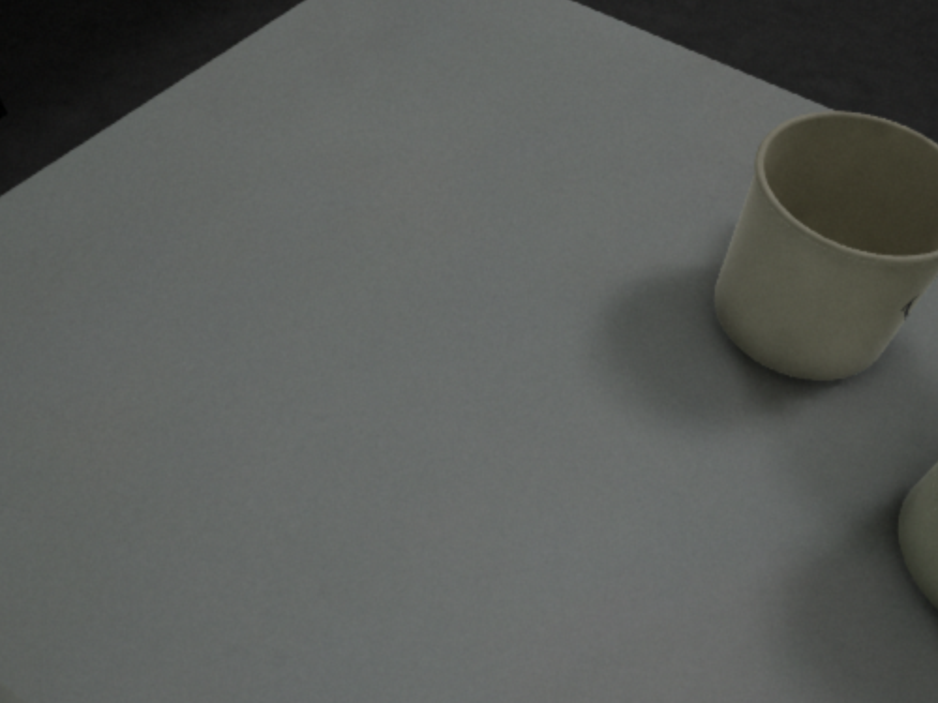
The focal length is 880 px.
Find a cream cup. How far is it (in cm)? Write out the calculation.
Position in the image: (858, 274)
Opposite edges: (741, 350), (912, 129)
Span in the image = √((912 - 741)² + (350 - 129)²) = 279 px
True span ≈ 12.2 cm
Distance = focal length · true span / span in the image = 880 · 12.2 / 279 = 38.5 cm
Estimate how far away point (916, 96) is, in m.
1.828
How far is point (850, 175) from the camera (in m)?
0.421
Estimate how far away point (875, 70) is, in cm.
187.2
